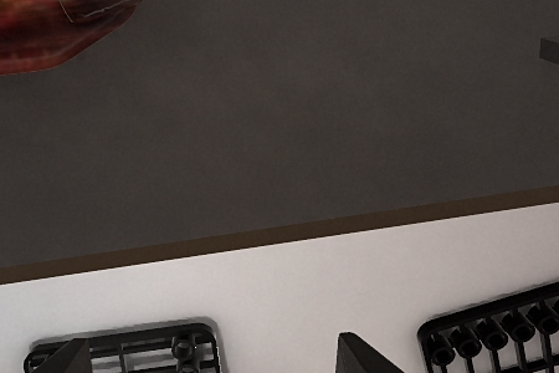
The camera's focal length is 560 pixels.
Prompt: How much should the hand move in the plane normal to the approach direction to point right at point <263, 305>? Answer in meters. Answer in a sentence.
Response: The in-plane displacement from the gripper axis to point <263, 305> amounts to 0.028 m right and 0.110 m down.

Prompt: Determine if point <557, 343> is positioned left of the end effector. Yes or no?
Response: no

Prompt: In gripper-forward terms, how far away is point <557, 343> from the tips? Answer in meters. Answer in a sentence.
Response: The along-axis distance from the fingertips to point <557, 343> works out to 0.170 m.

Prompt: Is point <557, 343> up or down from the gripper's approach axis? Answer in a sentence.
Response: In the end effector's frame, pointing straight at point <557, 343> requires the gripper to move down.

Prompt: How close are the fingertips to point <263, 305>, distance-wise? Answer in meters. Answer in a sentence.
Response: The gap from the gripper tips to point <263, 305> is around 0.199 m.

